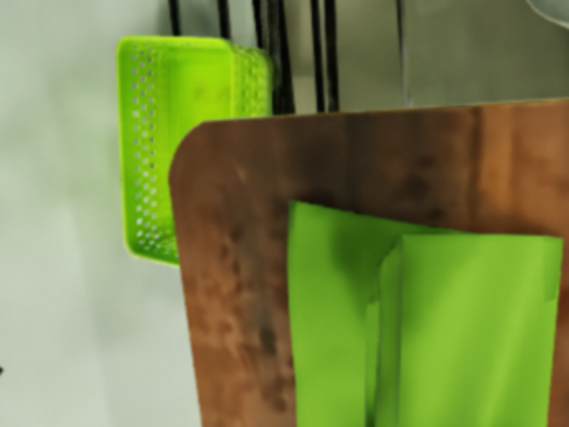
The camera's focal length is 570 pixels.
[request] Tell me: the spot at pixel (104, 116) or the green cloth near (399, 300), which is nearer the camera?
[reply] green cloth near (399, 300)
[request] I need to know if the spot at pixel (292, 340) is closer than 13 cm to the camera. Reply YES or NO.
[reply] NO
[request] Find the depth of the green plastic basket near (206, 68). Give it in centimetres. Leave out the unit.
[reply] 71.9
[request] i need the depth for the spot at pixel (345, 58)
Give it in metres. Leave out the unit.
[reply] 1.045
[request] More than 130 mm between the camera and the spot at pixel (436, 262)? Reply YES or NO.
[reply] YES
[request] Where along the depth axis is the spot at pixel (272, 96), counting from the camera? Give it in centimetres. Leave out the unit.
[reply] 68.1
